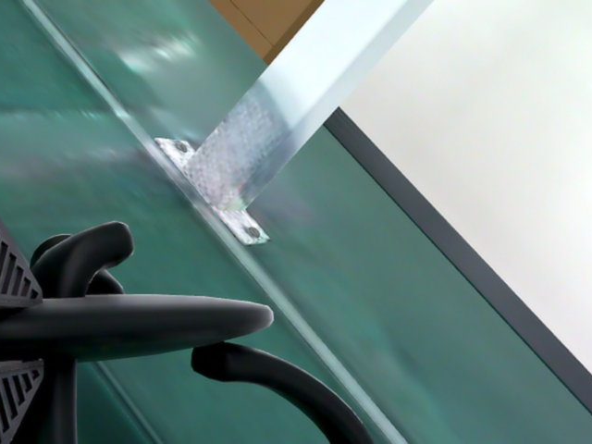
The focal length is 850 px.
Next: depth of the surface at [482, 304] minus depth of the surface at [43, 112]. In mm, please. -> ~392 millimetres.
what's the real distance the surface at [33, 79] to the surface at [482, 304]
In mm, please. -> ~557 millimetres.
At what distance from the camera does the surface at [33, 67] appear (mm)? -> ~578 millimetres.
